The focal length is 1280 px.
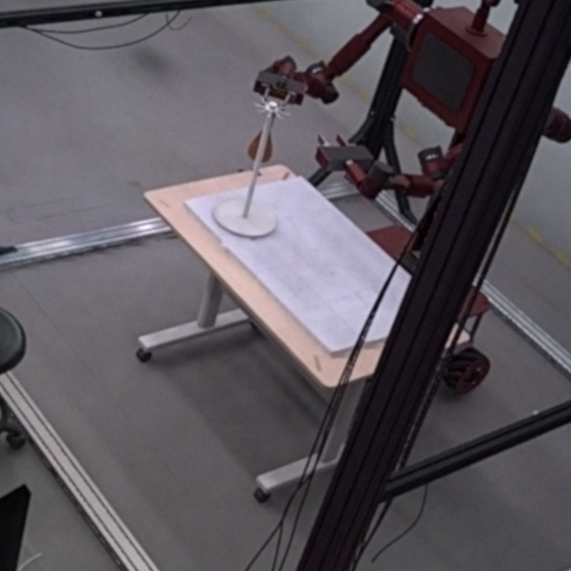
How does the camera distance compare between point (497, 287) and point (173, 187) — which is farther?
point (497, 287)

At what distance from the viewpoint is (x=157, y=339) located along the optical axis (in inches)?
174.82

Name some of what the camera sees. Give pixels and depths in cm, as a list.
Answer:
- white hook stand [247,225]: 409.9 cm

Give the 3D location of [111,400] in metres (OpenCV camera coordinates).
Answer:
(-0.580, 0.383, 4.270)

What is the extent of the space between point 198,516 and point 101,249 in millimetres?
1344

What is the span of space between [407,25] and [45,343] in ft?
5.335

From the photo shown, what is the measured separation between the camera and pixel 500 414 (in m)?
4.733

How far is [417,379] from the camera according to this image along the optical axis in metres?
2.473

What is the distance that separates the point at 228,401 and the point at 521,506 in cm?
106.0

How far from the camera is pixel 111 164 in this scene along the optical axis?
5.398 metres

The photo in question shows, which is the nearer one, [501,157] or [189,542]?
[501,157]

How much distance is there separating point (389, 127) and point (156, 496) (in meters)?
2.230

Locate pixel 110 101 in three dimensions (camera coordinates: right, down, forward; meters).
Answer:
(-0.793, -0.832, 5.807)

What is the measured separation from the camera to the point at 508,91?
206.5 centimetres

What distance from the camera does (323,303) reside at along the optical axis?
3.889 metres

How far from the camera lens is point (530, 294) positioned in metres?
5.423

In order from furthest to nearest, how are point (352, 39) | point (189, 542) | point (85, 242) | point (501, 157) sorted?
point (85, 242) > point (352, 39) > point (189, 542) > point (501, 157)

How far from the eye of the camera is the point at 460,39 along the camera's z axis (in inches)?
155.82
